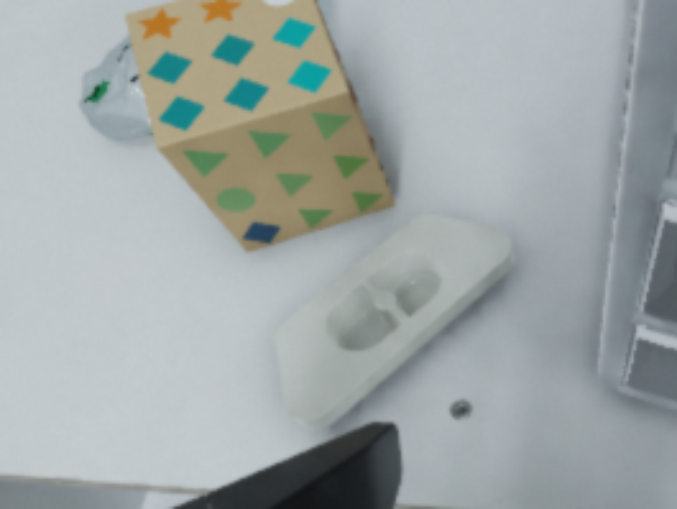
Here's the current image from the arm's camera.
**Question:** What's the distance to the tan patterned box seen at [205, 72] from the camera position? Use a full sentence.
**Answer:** The depth of the tan patterned box seen at [205, 72] is 23.9 centimeters.

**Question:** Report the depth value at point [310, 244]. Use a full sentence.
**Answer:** As far as I can tell, point [310, 244] is 27.0 centimeters from the camera.

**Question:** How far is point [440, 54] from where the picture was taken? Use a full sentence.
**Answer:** As far as I can tell, point [440, 54] is 30.2 centimeters from the camera.

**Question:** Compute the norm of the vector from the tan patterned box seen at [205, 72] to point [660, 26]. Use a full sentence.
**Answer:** The segment joining the tan patterned box seen at [205, 72] and point [660, 26] has a length of 17.1 centimeters.

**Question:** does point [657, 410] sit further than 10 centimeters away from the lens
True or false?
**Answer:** true

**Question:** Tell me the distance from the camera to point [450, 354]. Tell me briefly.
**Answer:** The depth of point [450, 354] is 22.9 centimeters.

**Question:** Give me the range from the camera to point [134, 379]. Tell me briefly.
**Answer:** The depth of point [134, 379] is 26.1 centimeters.

